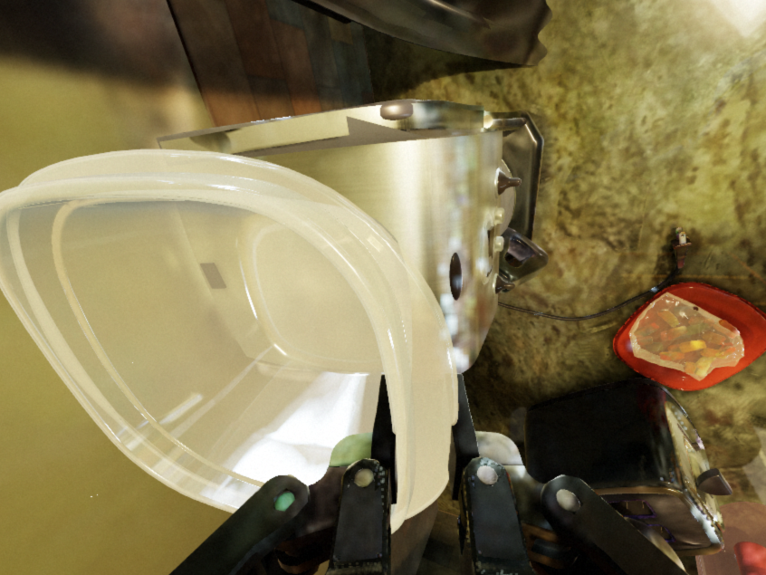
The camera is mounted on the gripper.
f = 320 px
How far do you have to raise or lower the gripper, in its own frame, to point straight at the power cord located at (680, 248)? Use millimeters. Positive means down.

38

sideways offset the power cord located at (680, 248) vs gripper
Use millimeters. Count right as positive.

332

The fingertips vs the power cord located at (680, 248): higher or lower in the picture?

lower

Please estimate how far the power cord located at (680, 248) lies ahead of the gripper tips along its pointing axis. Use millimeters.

298

